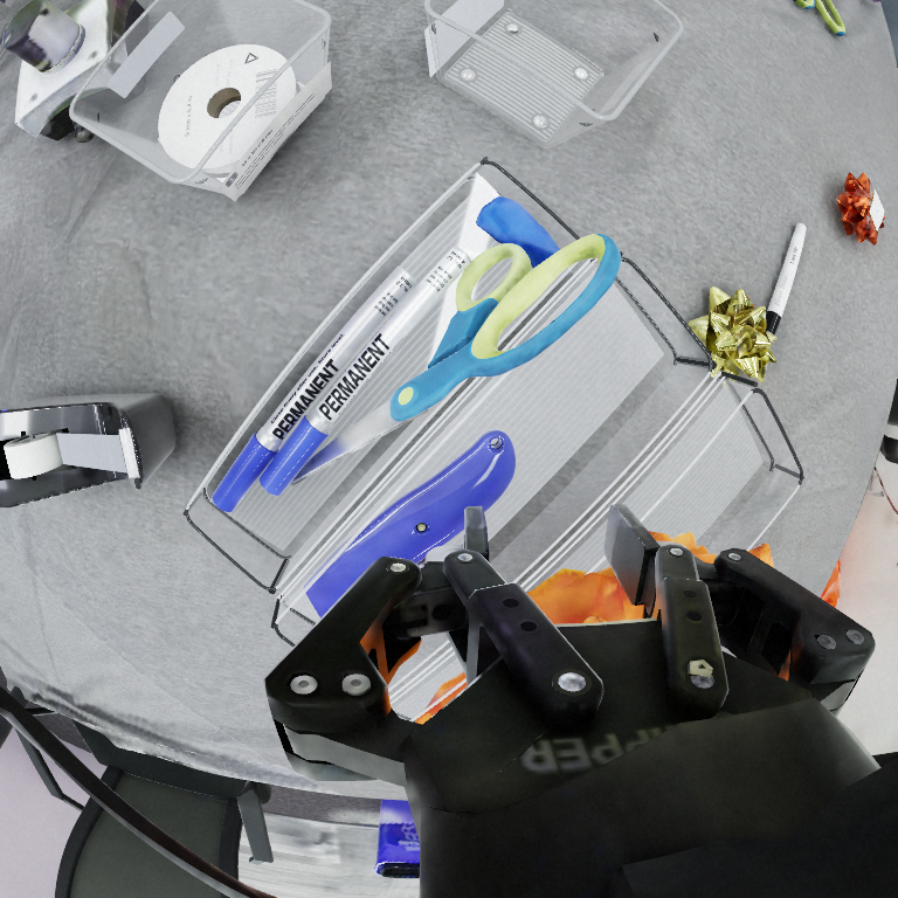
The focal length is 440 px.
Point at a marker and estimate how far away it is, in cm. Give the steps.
Pixel: (349, 384)
Edges: (314, 427), (462, 250)
Span in pixels = sqrt((462 - 314)^2 + (427 - 250)^2) = 231 px
Physical span ≈ 11.8 cm
Distance = focal length * physical span / span in pixels = 440 * 11.8 / 231 = 22.5 cm
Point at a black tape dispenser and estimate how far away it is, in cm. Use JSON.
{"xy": [75, 434], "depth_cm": 18.2}
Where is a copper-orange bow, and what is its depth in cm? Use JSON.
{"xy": [858, 216], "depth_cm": 22.0}
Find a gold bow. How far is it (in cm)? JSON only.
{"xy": [748, 351], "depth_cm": 24.7}
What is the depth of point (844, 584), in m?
1.12
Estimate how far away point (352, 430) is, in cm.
22.4
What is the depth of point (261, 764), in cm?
33.4
